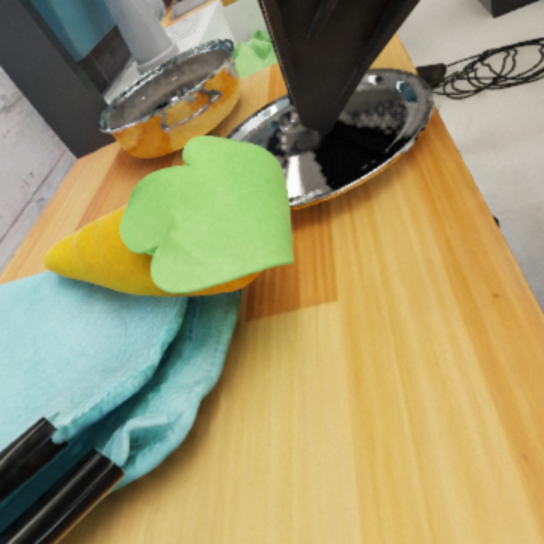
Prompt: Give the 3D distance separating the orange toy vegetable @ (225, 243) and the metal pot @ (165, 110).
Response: ~162 mm

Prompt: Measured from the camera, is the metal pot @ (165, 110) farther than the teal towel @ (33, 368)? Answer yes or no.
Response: yes

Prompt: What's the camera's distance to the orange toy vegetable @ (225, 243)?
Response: ~103 mm

